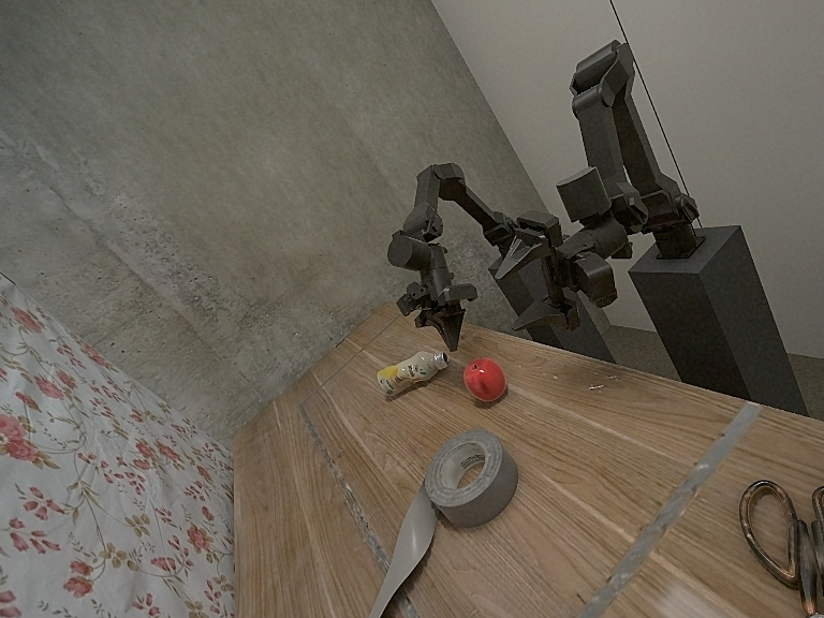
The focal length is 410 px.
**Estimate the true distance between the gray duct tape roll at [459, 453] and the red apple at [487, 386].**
Approximately 136 mm.

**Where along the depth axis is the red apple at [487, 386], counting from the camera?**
Approximately 735 mm.

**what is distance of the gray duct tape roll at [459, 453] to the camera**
Approximately 652 mm.

